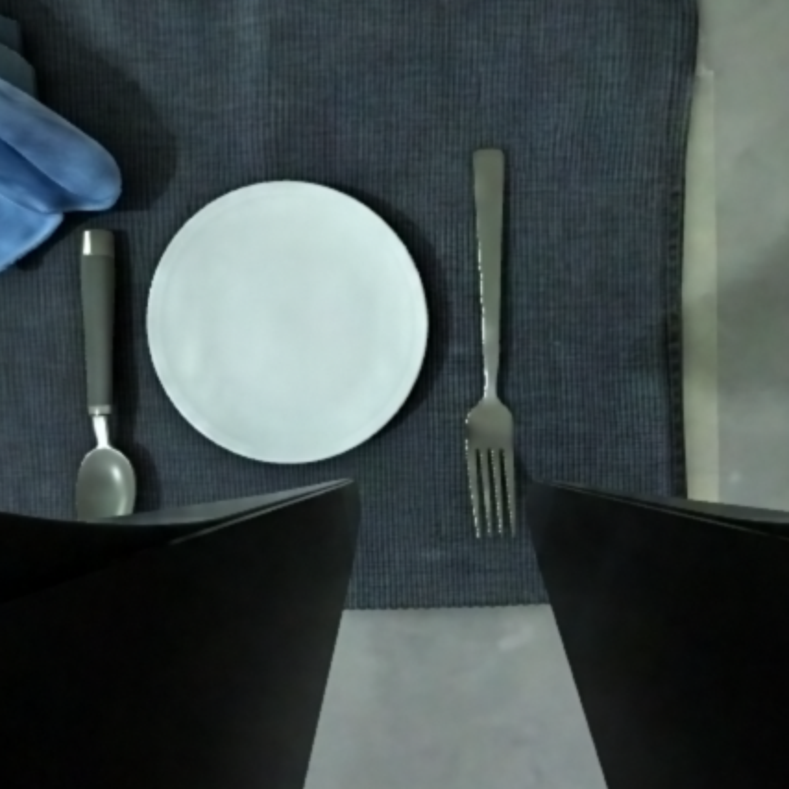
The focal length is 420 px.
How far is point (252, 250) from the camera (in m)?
0.214
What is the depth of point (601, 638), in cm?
6.3
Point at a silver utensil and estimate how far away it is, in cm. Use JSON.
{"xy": [109, 497], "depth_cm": 22.5}
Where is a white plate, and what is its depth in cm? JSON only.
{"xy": [257, 363], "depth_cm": 21.5}
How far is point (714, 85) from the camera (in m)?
0.222
